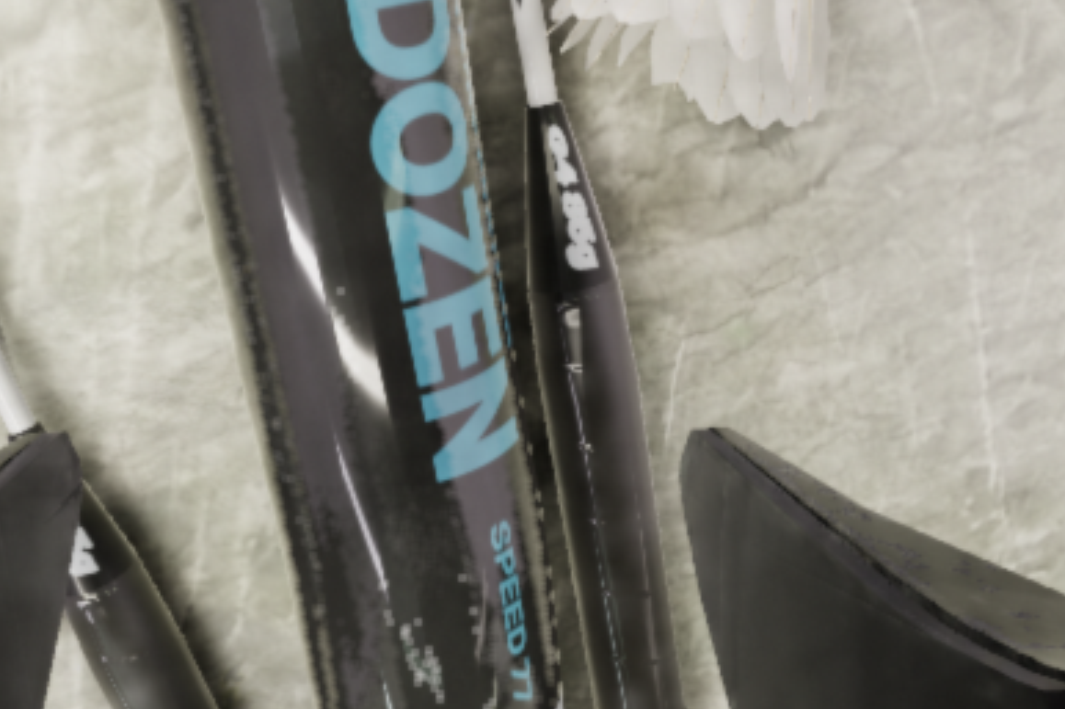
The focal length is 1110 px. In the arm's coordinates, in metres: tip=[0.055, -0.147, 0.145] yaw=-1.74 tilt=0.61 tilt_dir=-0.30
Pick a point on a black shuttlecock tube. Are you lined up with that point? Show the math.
Black shuttlecock tube: pixel (382, 544)
Spot straight below the gripper: (347, 273)
Gap right in the picture ≈ 0.005 m
Gap up in the picture ≈ -0.062 m
Picture right, in the arm's axes = (cos(yaw), sin(yaw)) = (cos(-1.74), sin(-1.74)) = (-0.168, -0.986)
Picture up, in the arm's axes = (-sin(yaw), cos(yaw)) = (0.986, -0.168)
Move = gap right × picture right + gap up × picture up = 0.005 × (-0.168, -0.986) + (-0.062) × (0.986, -0.168) = (-0.062, 0.005) m
New position = tip + move = (0.055, -0.147) + (-0.062, 0.005) = (-0.007, -0.142) m
Distance to move = √((-0.062)² + 0.005²) = 0.062 m
Lined up (within 0.02 m)? 0.062 ≥ 0.02, so no
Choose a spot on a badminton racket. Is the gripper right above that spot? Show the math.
Badminton racket: pixel (111, 619)
Spot straight below the gripper: (347, 273)
Gap right in the picture ≈ -0.066 m
Gap up in the picture ≈ -0.103 m
Picture right, in the arm's axes = (cos(yaw), sin(yaw)) = (cos(-1.74), sin(-1.74)) = (-0.168, -0.986)
Picture up, in the arm's axes = (-sin(yaw), cos(yaw)) = (0.986, -0.168)
Move = gap right × picture right + gap up × picture up = -0.066 × (-0.168, -0.986) + (-0.103) × (0.986, -0.168) = (-0.090, 0.082) m
New position = tip + move = (0.055, -0.147) + (-0.090, 0.082) = (-0.035, -0.065) m
Distance to move = √((-0.090)² + 0.082²) = 0.122 m
Lined up (within 0.02 m)? 0.122 ≥ 0.02, so no
